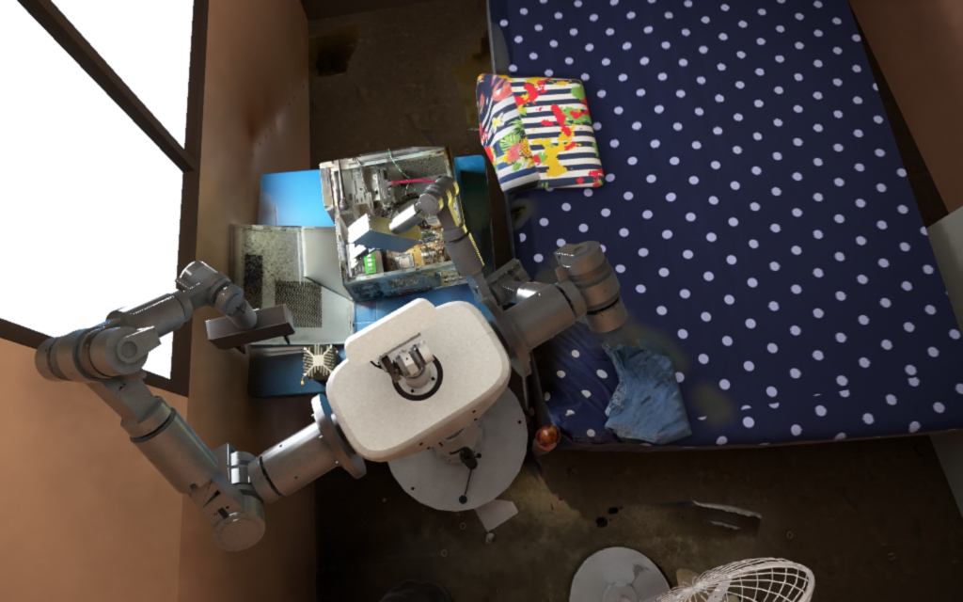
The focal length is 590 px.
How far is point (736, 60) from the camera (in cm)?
225.1
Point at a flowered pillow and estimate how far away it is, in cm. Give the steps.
Location: (513, 111)
Endpoints: (480, 135), (592, 125)
Span in pixels = √((592 − 480)² + (135 − 125)²) = 112 px
Physical span ≈ 41.7 cm
Depth = focal length × physical span / span in pixels = 590 × 41.7 / 112 = 219.7 cm
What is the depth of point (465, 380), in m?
1.051
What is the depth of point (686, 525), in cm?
224.1
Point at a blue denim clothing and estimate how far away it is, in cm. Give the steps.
Location: (635, 409)
Endpoints: (646, 440), (654, 353)
Span in pixels = √((654 − 646)² + (440 − 353)²) = 87 px
Physical span ≈ 26.7 cm
Depth = focal length × physical span / span in pixels = 590 × 26.7 / 87 = 181.1 cm
